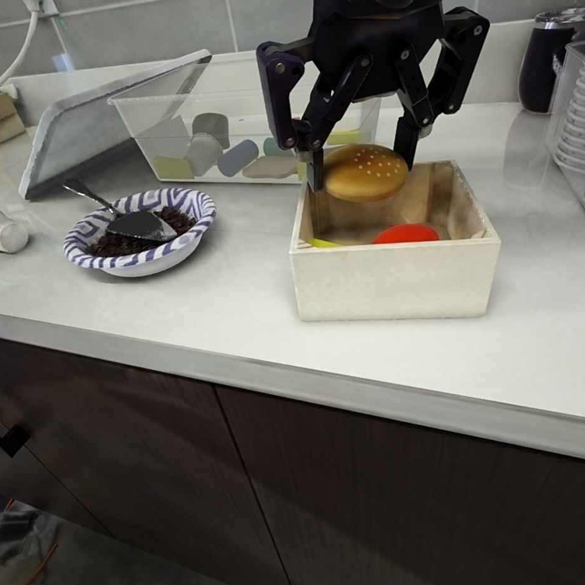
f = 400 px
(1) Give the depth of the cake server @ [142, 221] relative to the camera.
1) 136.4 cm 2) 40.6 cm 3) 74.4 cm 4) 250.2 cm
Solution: 2
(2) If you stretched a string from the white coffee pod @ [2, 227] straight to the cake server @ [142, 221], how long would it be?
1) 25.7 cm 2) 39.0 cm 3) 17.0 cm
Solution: 3
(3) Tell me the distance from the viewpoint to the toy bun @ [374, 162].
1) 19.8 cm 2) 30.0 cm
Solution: 2
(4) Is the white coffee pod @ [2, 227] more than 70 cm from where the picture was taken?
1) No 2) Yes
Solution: 1
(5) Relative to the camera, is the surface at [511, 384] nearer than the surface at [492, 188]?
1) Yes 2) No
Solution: 1
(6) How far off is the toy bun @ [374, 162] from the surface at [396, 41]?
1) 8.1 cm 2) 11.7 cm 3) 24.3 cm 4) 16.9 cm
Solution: 1
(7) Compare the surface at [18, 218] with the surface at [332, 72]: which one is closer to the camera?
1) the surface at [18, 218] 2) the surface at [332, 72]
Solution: 2
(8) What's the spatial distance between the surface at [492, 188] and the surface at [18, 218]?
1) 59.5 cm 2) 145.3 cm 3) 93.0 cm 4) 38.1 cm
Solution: 1
